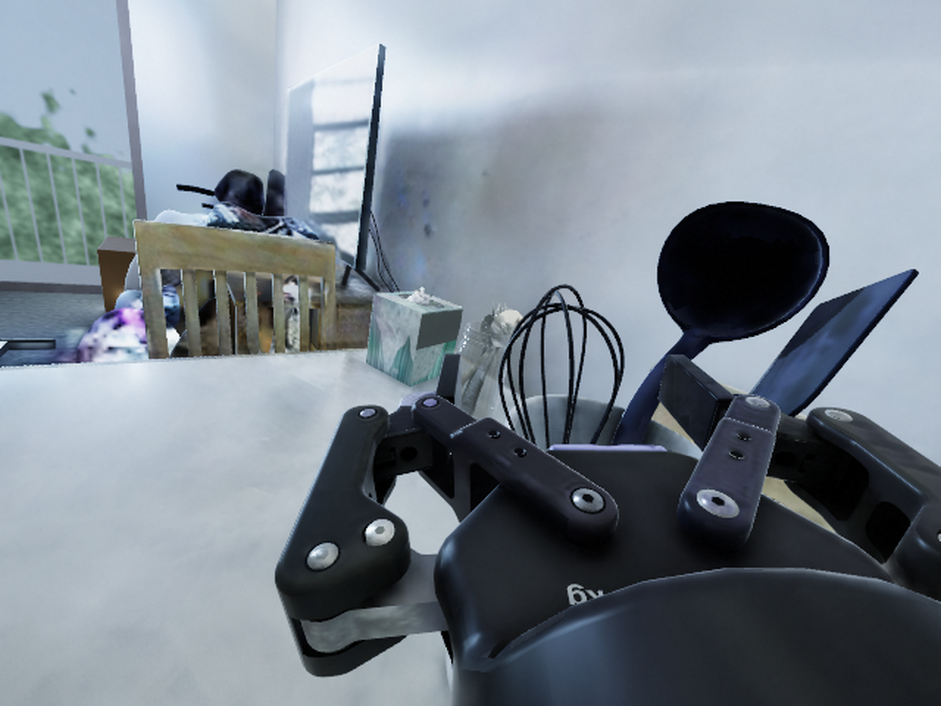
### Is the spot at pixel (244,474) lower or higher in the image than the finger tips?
Lower.

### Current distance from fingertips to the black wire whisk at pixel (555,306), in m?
0.025m.

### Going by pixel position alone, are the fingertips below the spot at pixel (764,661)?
No.

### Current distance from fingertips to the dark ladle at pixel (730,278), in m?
0.164m.

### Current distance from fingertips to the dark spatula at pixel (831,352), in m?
0.127m.

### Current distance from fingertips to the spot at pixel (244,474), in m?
0.347m.

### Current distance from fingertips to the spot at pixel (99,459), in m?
0.436m.

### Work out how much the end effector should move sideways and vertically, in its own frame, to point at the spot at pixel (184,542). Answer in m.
Left: 0.265m, down: 0.180m.

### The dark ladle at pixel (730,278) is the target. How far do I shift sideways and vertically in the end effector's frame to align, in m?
Right: 0.132m, up: 0.018m.

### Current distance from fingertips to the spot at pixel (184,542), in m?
0.323m.

